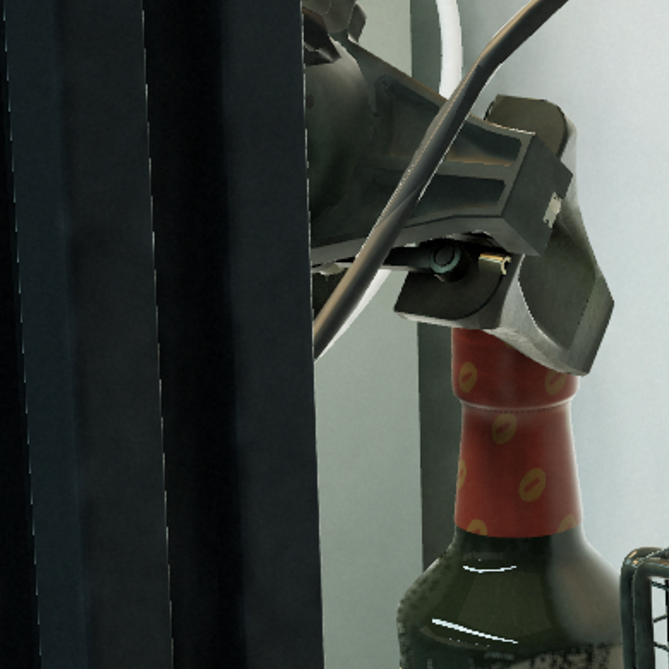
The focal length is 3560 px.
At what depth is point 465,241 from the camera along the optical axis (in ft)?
2.545

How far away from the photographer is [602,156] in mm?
1395

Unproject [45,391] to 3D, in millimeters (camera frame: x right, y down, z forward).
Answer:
(-29, 6, 363)

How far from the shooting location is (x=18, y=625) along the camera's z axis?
15.05 inches

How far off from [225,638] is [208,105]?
5.8 cm

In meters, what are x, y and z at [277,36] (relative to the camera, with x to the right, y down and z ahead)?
(-0.006, -0.030, 0.365)

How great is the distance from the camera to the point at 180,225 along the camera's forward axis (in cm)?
36.8

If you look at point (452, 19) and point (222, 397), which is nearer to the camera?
point (222, 397)

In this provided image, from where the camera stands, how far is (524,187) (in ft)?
2.469

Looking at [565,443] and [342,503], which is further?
[342,503]

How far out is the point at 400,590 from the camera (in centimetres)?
135.4

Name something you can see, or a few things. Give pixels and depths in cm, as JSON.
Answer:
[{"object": "black wire rack", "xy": [637, 568], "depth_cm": 69.1}]

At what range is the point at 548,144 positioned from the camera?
77.9 cm

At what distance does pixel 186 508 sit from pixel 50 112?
0.157ft

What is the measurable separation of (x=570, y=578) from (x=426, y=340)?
63.8 cm

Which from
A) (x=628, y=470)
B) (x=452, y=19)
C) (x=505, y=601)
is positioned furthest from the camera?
(x=628, y=470)

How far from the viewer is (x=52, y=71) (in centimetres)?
35.1
